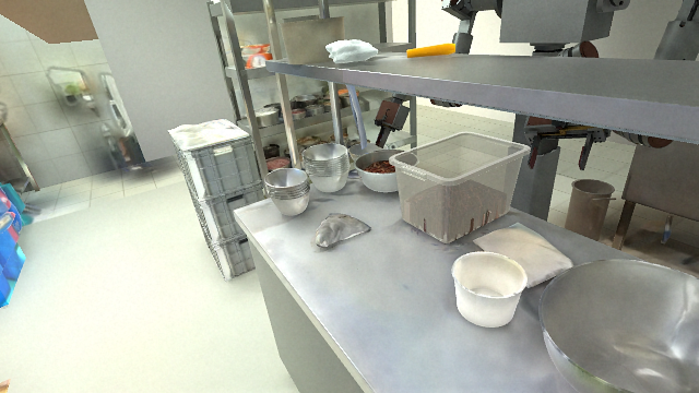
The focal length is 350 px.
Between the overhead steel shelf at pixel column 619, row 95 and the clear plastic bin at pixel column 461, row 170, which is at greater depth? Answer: clear plastic bin
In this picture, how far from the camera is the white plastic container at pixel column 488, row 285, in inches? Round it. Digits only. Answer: 31
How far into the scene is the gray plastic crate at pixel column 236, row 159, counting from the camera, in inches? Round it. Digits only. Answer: 78
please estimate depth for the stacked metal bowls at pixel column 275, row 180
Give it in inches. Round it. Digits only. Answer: 47
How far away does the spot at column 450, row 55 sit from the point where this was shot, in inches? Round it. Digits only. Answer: 31
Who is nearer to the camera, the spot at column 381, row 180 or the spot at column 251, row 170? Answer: spot at column 381, row 180
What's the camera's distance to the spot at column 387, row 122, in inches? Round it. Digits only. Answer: 51
